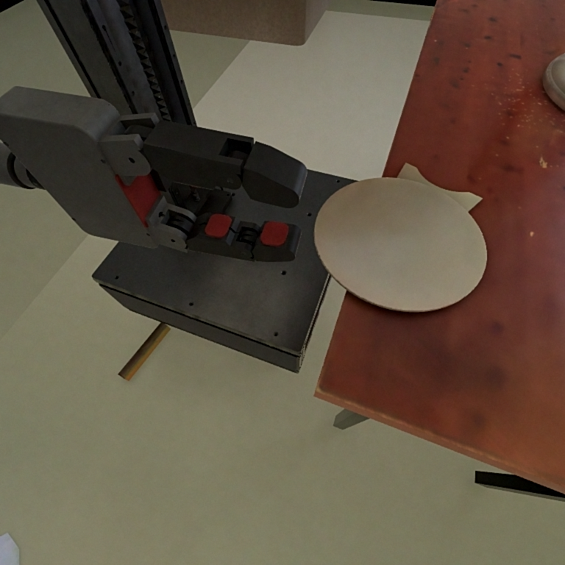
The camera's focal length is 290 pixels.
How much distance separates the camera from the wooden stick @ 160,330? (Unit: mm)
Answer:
Approx. 1017 millimeters.
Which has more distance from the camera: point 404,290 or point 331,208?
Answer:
Point 331,208.
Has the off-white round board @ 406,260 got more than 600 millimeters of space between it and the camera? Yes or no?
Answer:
No.
